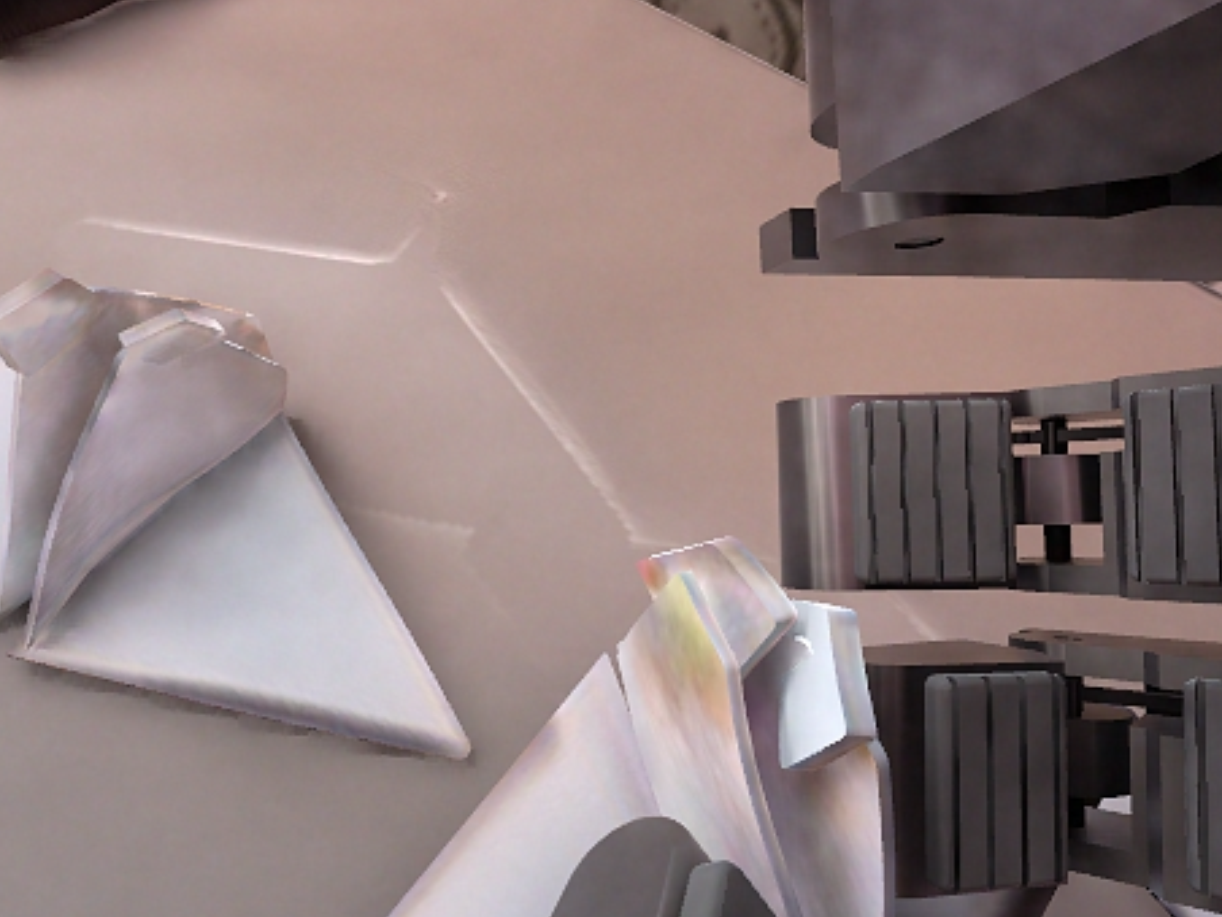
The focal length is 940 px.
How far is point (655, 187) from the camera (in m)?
0.27
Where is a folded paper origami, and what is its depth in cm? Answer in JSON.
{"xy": [20, 480], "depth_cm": 14.4}
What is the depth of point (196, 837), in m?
0.14
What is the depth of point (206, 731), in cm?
15.4
